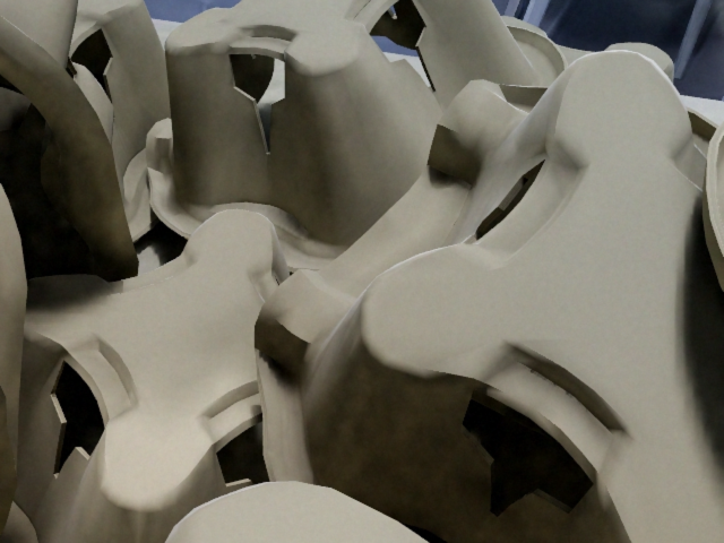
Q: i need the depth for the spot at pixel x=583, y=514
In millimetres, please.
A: It's about 119 millimeters away.
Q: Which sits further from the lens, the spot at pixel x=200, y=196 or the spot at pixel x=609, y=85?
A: The spot at pixel x=200, y=196, I'd say.
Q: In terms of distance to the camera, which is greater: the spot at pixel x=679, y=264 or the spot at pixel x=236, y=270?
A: The spot at pixel x=236, y=270 is the farther one.
